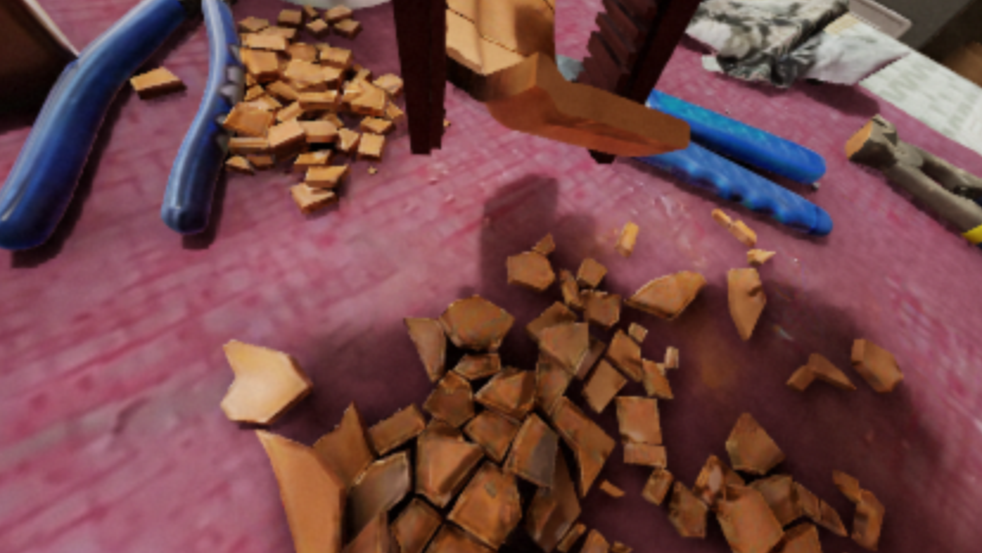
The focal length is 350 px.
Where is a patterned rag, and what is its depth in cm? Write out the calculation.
Pixel: (800, 43)
Opposite edges: (697, 42), (884, 38)
Apparent span = √((884 - 697)² + (42 - 38)²) = 187 px
True span ≈ 13.8 cm
Depth = focal length · true span / apparent span = 350 · 13.8 / 187 = 25.8 cm
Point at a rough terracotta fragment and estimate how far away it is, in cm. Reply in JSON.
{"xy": [589, 442], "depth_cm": 10.6}
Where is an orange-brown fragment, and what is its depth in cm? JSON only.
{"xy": [300, 74], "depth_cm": 16.0}
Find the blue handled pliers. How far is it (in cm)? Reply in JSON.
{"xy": [58, 122], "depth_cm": 11.9}
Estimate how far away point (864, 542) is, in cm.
10.7
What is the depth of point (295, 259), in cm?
12.3
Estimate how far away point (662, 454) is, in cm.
10.8
